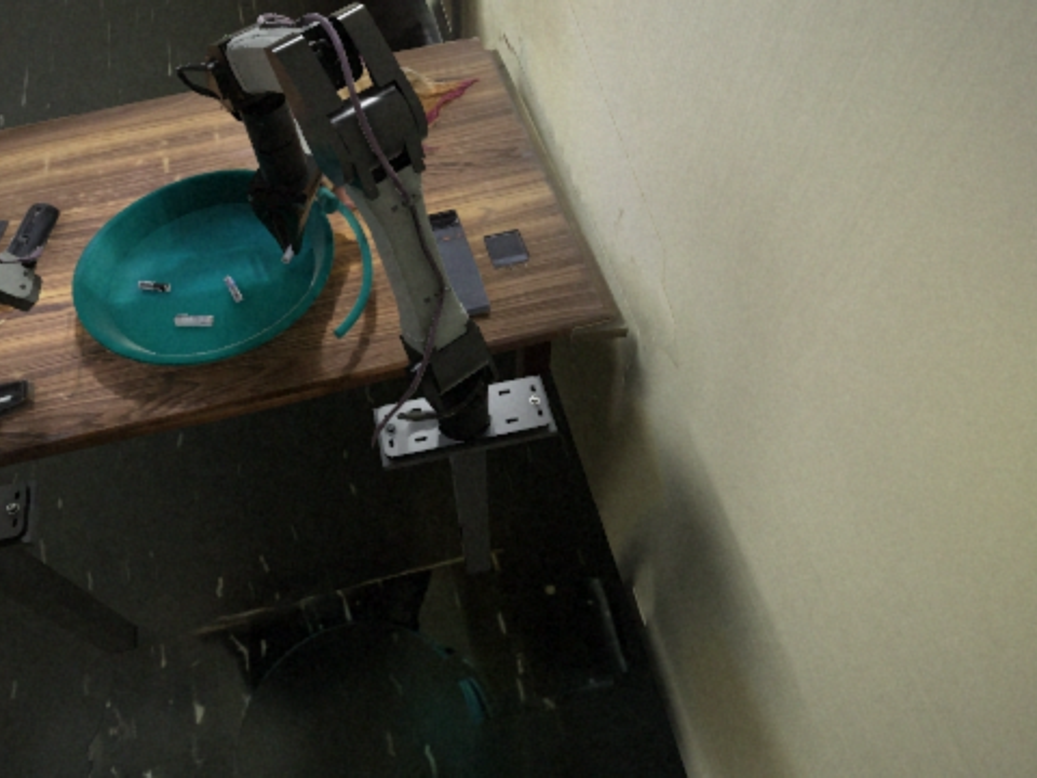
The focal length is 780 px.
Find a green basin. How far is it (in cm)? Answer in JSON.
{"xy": [186, 253], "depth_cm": 112.5}
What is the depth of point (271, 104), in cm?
87.9
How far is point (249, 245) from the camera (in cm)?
112.3
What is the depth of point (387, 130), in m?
0.663
